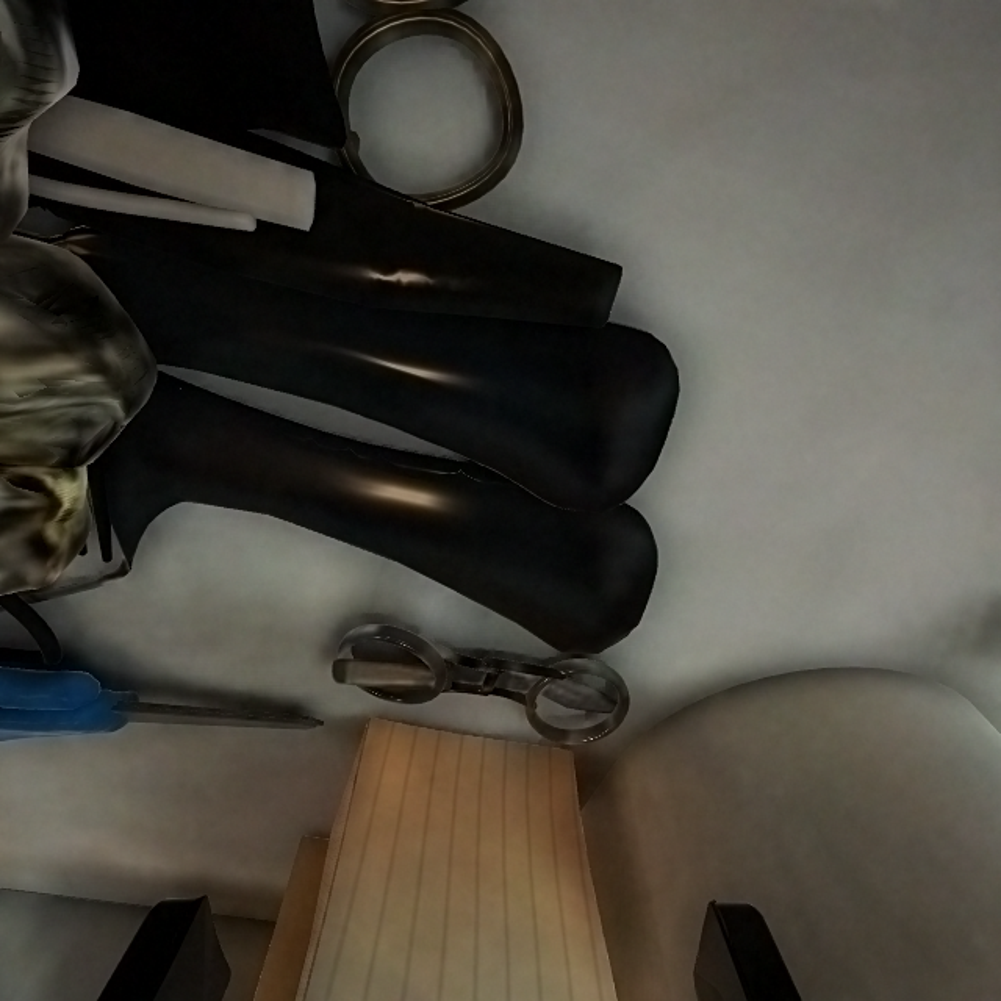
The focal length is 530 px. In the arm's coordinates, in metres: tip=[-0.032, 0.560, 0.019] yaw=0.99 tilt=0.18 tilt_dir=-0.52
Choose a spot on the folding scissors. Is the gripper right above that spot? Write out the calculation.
Folding scissors: pixel (487, 676)
Spot straight below the gripper: (472, 668)
Offset right in the image ≈ 0.004 m
Offset up in the image ≈ -0.004 m
Image right, in the arm's axes = (cos(yaw), sin(yaw)) = (cos(0.99), sin(0.99)) = (0.549, 0.836)
Image up, in the arm's axes = (-sin(yaw), cos(yaw)) = (-0.836, 0.549)
Move = offset right × image right + offset up × image up = 0.004 × (0.549, 0.836) + (-0.004) × (-0.836, 0.549) = (0.006, 0.001) m
Goal = tip + move = (-0.032, 0.560) + (0.006, 0.001) = (-0.026, 0.561) m
Distance to move = √(0.006² + 0.001²) = 0.006 m
Lined up (within 0.02 m)? 0.006 < 0.02, so yes
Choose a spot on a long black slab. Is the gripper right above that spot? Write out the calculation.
Long black slab: pixel (166, 185)
Spot straight below the gripper: (472, 668)
Offset right in the image ≈ -0.036 m
Offset up in the image ≈ 0.101 m
Image right, in the arm's axes = (cos(yaw), sin(yaw)) = (cos(0.99), sin(0.99)) = (0.549, 0.836)
Image up, in the arm's axes = (-sin(yaw), cos(yaw)) = (-0.836, 0.549)
Move = offset right × image right + offset up × image up = -0.036 × (0.549, 0.836) + 0.101 × (-0.836, 0.549) = (-0.104, 0.025) m
Goal = tip + move = (-0.032, 0.560) + (-0.104, 0.025) = (-0.136, 0.585) m
Distance to move = √((-0.104)² + 0.025²) = 0.107 m
Lined up (within 0.02 m)? 0.107 ≥ 0.02, so no
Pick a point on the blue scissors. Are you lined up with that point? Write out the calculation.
Blue scissors: pixel (102, 712)
Spot straight below the gripper: (472, 668)
Offset right in the image ≈ -0.087 m
Offset up in the image ≈ -0.006 m
Image right, in the arm's axes = (cos(yaw), sin(yaw)) = (cos(0.99), sin(0.99)) = (0.549, 0.836)
Image up, in the arm's axes = (-sin(yaw), cos(yaw)) = (-0.836, 0.549)
Move = offset right × image right + offset up × image up = -0.087 × (0.549, 0.836) + (-0.006) × (-0.836, 0.549) = (-0.043, -0.076) m
Goal = tip + move = (-0.032, 0.560) + (-0.043, -0.076) = (-0.075, 0.484) m
Distance to move = √((-0.043)² + (-0.076)²) = 0.087 m
Lined up (within 0.02 m)? 0.087 ≥ 0.02, so no
